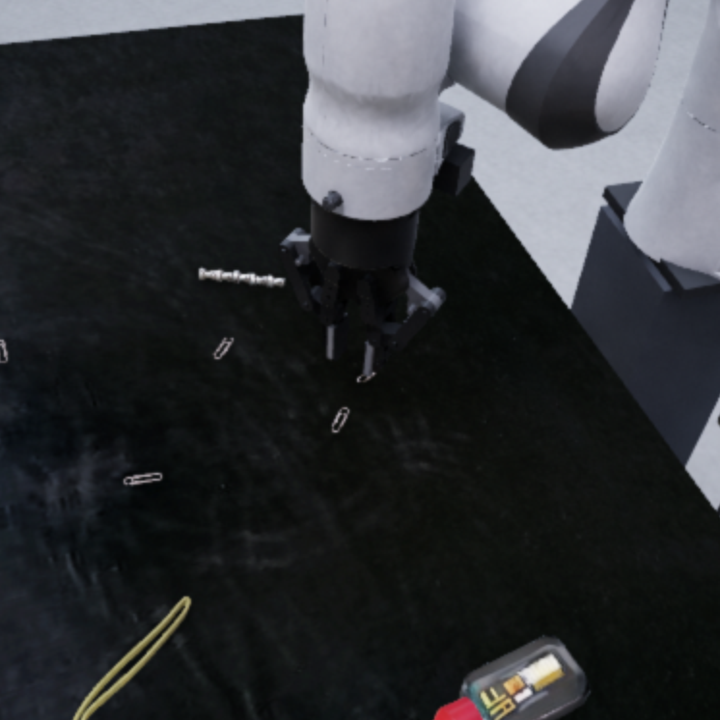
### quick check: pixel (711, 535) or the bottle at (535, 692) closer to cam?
The bottle at (535, 692)

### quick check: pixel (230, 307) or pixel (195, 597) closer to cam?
Pixel (195, 597)

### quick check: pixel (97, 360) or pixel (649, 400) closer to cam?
Pixel (97, 360)

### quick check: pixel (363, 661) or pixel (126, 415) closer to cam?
Pixel (363, 661)

